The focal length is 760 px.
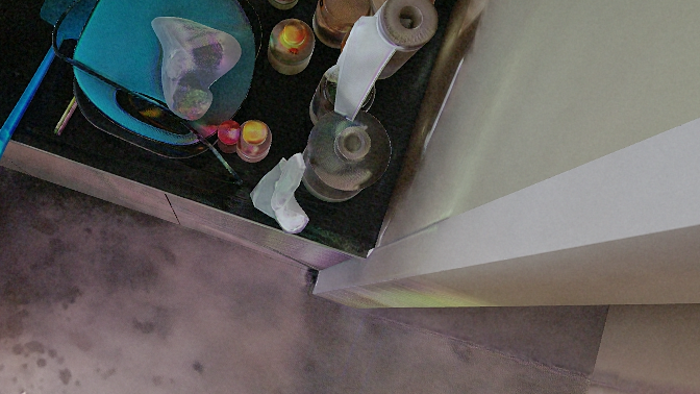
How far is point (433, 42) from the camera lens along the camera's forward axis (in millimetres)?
1630

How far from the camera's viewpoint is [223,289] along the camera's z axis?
2244 mm

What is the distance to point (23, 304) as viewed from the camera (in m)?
2.144

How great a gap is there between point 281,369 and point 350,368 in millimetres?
205

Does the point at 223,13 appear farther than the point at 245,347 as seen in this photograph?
No

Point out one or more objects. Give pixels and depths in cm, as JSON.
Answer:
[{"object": "paper towel roll", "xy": [372, 41], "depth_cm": 129.4}, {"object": "translucent grey container", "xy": [364, 155], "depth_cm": 131.0}, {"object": "blue spatula", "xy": [1, 144], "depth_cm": 143.9}]

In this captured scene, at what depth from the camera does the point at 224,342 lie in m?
2.222

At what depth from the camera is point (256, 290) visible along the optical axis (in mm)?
2259

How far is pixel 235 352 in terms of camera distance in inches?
87.55

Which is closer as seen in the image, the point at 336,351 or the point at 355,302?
the point at 355,302

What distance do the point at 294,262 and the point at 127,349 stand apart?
1.773ft

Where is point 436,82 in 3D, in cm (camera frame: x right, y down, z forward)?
(17.1, -22.5, 150.8)

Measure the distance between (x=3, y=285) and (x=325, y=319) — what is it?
3.047 ft

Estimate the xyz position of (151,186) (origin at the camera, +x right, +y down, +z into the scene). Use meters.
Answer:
(-0.390, -0.021, 1.488)

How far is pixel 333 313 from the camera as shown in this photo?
7.506ft

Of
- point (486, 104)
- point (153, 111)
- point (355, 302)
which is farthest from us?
point (355, 302)

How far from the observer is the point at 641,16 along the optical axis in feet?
2.142

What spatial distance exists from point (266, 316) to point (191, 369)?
0.263 metres
